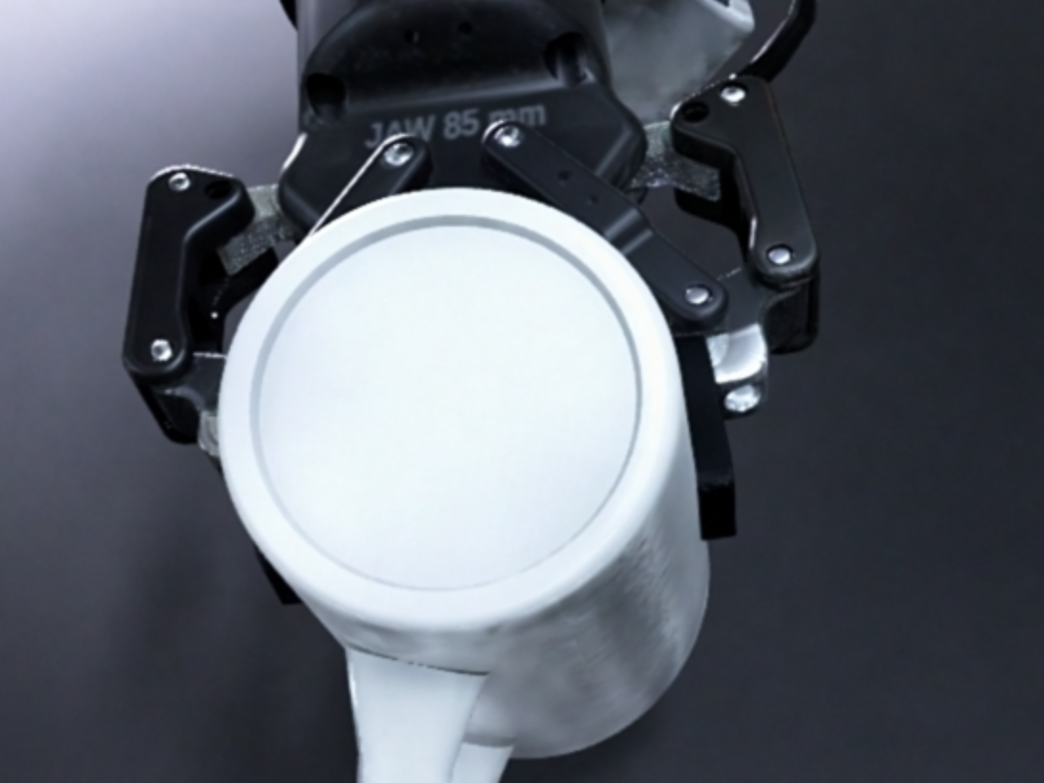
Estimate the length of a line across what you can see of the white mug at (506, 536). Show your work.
Actual size ≈ 6.6 cm
Opposite edges: (303, 600), (696, 477)
Size in pixels = √((696 − 303)² + (600 − 477)²) = 412 px
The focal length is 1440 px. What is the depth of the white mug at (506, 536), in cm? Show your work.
Distance = focal length × actual size / size in pixels = 1440 × 6.6 / 412 = 23.1 cm
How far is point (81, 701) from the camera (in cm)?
38.8
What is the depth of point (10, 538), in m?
0.440
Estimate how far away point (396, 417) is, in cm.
21.6
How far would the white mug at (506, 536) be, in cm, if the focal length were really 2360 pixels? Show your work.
Distance = focal length × actual size / size in pixels = 2360 × 6.6 / 412 = 37.8 cm
